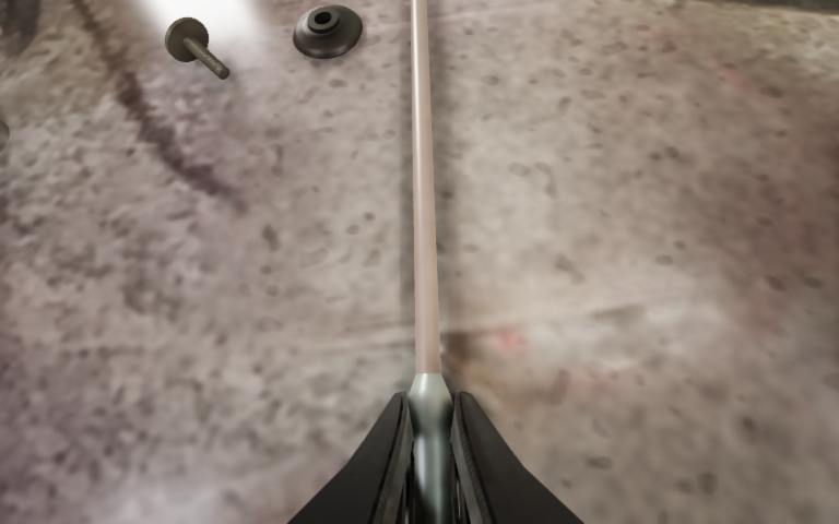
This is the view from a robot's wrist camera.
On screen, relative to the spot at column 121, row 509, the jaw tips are higher.
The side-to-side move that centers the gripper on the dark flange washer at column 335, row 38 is 4 cm to the left.
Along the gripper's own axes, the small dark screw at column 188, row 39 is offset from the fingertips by 10 cm to the left, 11 cm up and 10 cm forward.
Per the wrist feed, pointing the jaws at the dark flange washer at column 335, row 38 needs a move up.
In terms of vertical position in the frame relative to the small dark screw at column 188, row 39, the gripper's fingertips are further down.
